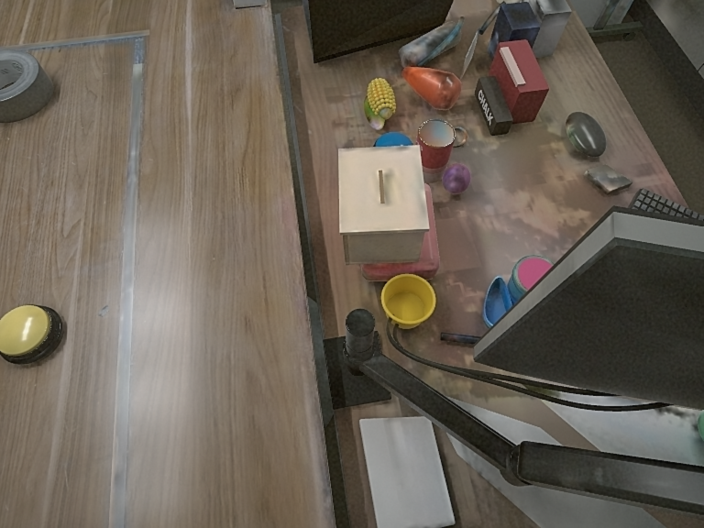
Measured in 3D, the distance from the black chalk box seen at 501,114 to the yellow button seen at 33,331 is 881 mm.
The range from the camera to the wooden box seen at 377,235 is 669 mm.
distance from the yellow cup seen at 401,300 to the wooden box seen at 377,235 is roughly 158 mm
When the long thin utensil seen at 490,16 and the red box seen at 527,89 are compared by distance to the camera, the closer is the red box.
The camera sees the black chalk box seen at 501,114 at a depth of 925 mm.
